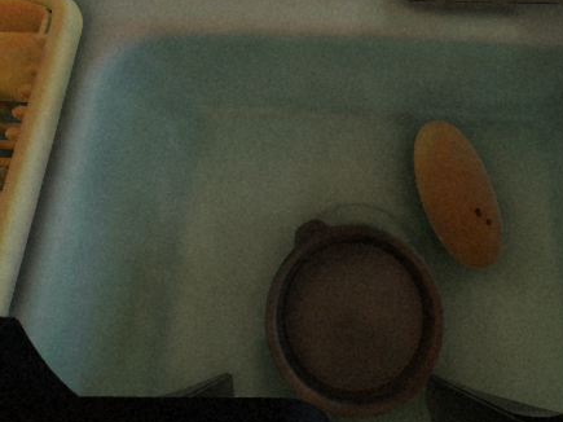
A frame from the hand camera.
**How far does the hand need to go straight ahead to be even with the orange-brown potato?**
approx. 25mm

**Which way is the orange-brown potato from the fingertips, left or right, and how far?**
58mm to the right

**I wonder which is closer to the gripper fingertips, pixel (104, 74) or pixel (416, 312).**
pixel (416, 312)

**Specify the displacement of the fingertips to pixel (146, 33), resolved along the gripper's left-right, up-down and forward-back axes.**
70mm to the left, then 127mm up, then 45mm forward

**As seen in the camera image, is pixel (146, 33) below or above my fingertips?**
above

